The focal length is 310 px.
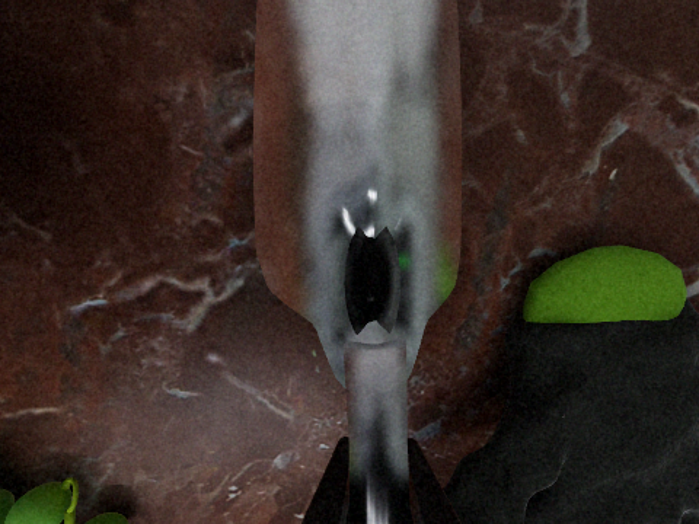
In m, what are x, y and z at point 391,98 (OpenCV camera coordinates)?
(0.009, -0.033, 0.062)

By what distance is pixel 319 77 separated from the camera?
67 millimetres

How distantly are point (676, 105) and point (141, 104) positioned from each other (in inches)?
9.07

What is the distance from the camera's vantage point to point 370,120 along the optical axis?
0.197 ft

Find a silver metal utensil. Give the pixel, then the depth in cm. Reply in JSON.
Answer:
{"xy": [318, 178], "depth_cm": 6.8}

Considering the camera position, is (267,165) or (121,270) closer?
(267,165)

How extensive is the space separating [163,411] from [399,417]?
12.0 cm

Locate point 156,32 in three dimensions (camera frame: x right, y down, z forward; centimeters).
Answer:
(-6.9, -8.3, 11.4)

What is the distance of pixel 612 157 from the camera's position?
140mm

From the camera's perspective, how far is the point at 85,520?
0.459ft

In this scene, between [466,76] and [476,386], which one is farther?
[476,386]

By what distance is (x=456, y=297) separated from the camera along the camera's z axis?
0.142 meters

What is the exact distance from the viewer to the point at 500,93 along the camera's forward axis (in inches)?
5.12

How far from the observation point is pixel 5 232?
11.9 cm

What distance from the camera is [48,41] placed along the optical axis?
11.1cm

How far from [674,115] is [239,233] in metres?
0.205

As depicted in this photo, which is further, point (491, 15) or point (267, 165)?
point (491, 15)

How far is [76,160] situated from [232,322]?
0.272 feet
